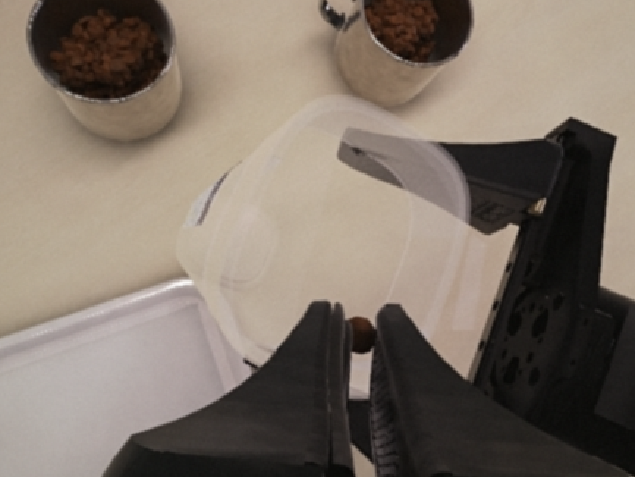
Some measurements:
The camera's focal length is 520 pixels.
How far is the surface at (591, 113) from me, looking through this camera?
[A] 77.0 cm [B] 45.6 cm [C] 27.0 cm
[B]
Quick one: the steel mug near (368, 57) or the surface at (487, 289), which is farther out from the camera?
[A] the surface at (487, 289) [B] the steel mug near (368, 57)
[A]
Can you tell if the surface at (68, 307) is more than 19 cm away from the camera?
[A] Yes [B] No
[A]
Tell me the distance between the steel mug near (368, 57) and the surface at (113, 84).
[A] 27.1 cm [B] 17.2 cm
[B]
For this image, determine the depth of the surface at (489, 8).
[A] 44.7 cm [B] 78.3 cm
[A]
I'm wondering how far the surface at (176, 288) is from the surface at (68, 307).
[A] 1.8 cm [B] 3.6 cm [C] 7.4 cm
[C]
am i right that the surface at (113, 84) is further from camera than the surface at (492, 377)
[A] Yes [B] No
[A]
